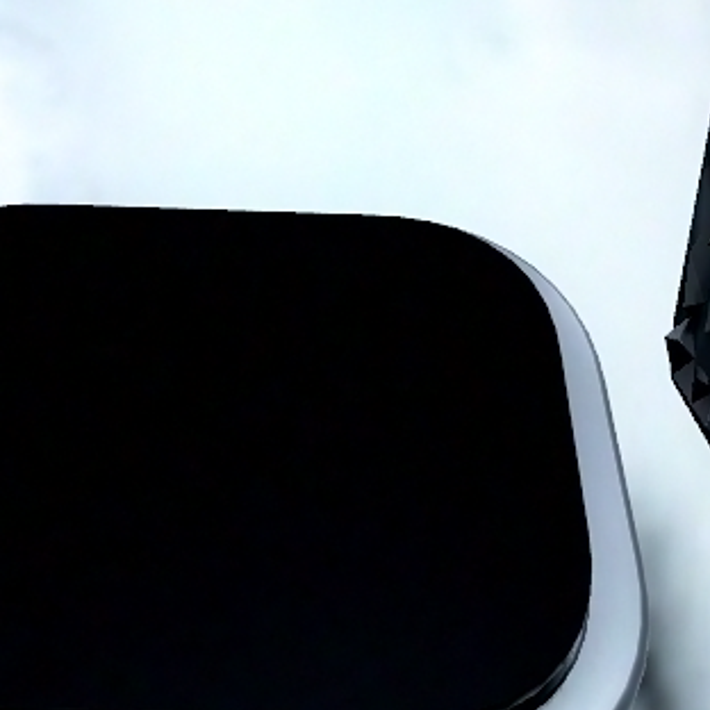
- How far is the spot at (636, 194) from me, looking through this camera? Tell me briefly.
- Estimated at 152mm.
- When you look at this photo, can you tell me which of the two, the spot at (708, 387) or the spot at (105, 171), is positioned farther away from the camera that took it? Tell me briefly.
- The spot at (105, 171) is farther.
- In this picture, how far from the camera is the spot at (401, 501)? Tell me briefly.
- Close to 95mm.
- Distance of the spot at (342, 19) from the lens? Tell me briefly.
- It's roughly 166mm from the lens.
- Tell me how far into the scene the spot at (504, 146) sits, measured from the camera. Tell me briefly.
- Its depth is about 155mm.
- Let me know the depth of the spot at (337, 67). Tell me briefly.
- It's 161mm away.
